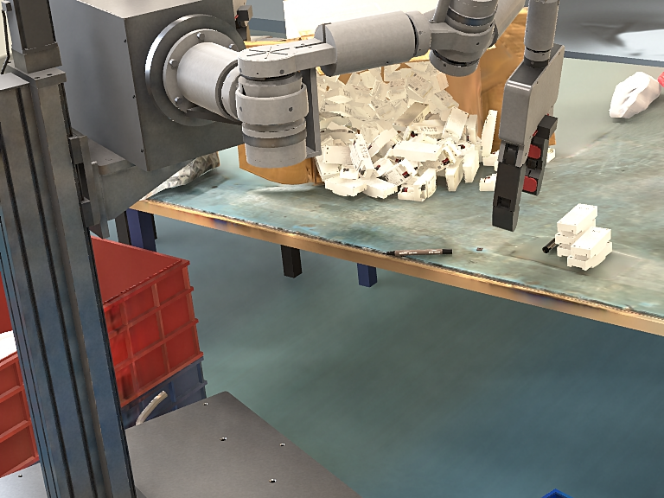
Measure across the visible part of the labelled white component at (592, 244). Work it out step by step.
Real size ≈ 4.5 cm
Edge pixels: (582, 234), (600, 252)
Size in the image = sqrt((600 - 582)^2 + (252 - 234)^2) = 25 px
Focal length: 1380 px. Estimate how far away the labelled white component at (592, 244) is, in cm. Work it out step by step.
Depth = focal length * real size / size in the image = 1380 * 4.5 / 25 = 248.4 cm
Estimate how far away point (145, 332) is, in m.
3.144
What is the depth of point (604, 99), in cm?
320.5
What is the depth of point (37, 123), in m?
2.112
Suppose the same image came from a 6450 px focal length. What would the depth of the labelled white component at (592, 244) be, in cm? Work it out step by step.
Depth = focal length * real size / size in the image = 6450 * 4.5 / 25 = 1161.0 cm
